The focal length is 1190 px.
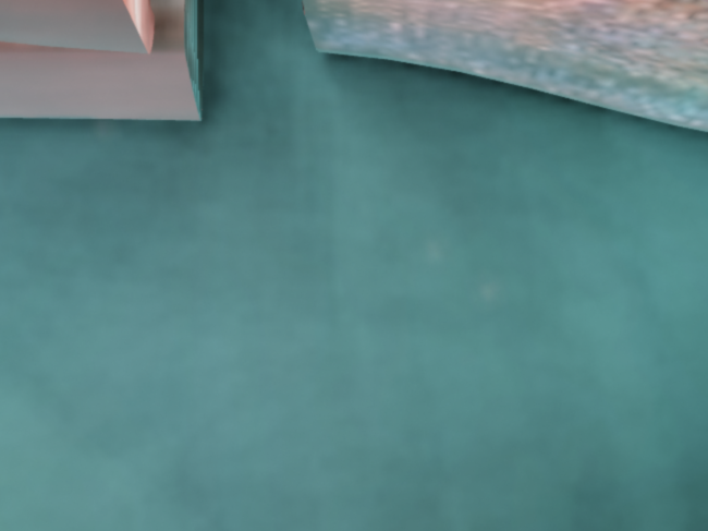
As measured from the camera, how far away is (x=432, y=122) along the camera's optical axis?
266 millimetres

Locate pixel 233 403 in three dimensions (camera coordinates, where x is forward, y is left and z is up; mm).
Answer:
(258, 26, -30)

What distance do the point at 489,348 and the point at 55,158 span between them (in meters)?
0.10

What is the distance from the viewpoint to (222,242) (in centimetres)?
26.1

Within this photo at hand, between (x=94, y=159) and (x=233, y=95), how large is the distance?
33 mm

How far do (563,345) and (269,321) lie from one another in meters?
0.07

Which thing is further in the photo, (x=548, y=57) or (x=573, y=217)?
(x=573, y=217)

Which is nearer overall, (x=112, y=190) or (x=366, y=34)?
(x=366, y=34)

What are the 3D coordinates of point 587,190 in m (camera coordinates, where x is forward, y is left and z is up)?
(0.265, -0.052, 0.017)

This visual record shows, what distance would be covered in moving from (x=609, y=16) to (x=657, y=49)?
14mm

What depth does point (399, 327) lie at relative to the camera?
0.26m

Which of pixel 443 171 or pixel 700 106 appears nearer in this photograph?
pixel 700 106

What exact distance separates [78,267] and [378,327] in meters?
0.07

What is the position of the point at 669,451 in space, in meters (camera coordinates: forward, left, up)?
(0.260, -0.069, -0.041)

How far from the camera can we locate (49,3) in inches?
6.04

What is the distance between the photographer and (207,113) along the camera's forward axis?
264 millimetres

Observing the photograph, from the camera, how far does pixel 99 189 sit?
26.2 cm

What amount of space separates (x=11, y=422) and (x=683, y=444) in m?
0.14

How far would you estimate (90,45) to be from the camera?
17.9 cm

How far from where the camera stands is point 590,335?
262 mm

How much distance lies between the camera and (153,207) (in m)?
0.26
